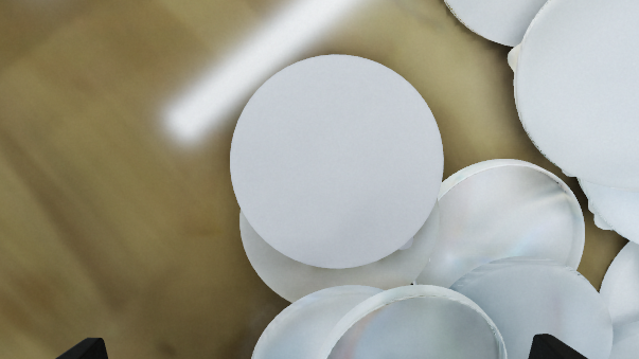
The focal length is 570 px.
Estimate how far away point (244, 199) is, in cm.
14.4
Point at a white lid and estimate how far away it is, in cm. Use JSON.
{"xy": [342, 150], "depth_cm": 14.4}
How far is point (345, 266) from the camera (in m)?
0.146
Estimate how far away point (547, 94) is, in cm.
13.8
